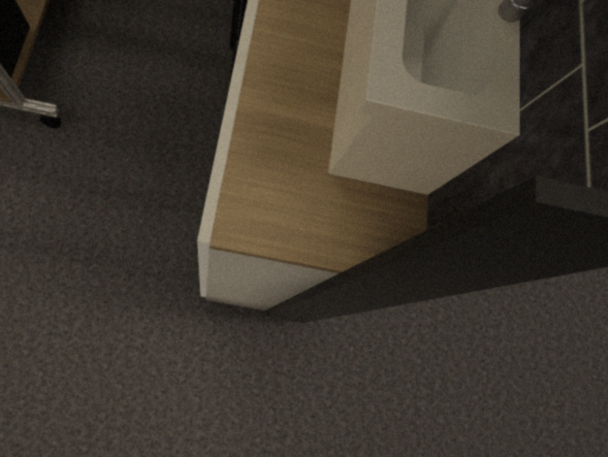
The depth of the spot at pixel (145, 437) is 67.5 centimetres.
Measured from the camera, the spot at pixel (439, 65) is 41.1 centimetres away.
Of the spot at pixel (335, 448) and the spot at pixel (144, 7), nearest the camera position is the spot at pixel (335, 448).
